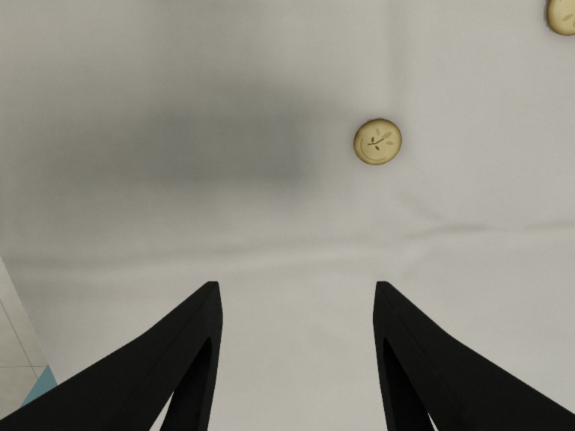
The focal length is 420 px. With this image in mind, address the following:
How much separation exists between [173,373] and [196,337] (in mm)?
14

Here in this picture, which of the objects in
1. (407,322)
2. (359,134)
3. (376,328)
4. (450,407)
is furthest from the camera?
(359,134)

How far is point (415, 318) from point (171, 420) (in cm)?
5.8

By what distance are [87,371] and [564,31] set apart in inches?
8.99

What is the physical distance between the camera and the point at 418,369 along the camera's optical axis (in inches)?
2.96

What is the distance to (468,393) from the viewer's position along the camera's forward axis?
0.197 feet

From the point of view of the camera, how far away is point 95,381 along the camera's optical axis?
0.06 meters

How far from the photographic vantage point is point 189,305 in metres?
0.09

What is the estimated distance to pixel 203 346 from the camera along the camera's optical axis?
10.4 centimetres

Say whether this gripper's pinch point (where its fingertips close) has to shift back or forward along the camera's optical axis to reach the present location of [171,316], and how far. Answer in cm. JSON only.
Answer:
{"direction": "back", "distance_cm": 2.7}

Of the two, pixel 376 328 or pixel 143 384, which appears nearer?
pixel 143 384

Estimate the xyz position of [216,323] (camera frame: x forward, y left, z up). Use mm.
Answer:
(110, 19, -28)

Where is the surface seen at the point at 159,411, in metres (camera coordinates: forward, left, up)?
(0.071, 0.022, -0.033)

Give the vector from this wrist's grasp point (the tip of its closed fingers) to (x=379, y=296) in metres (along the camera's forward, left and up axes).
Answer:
(-0.010, -0.021, 0.003)

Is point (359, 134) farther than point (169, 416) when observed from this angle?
Yes

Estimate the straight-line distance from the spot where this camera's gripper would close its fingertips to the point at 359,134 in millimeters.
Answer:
125

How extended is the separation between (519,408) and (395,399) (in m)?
0.04

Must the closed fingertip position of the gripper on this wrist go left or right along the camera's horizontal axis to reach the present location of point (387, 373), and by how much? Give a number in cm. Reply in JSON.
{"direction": "right", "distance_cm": 2.1}

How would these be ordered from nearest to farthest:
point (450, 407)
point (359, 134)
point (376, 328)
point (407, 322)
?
point (450, 407) → point (407, 322) → point (376, 328) → point (359, 134)

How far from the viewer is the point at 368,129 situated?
215mm

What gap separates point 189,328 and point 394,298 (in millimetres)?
46

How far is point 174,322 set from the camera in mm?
86

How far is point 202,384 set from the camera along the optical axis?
0.10m

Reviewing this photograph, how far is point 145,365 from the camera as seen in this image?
0.225ft

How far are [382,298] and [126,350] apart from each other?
0.06 meters

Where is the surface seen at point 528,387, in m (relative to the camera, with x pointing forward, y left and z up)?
(0.061, -0.035, -0.025)
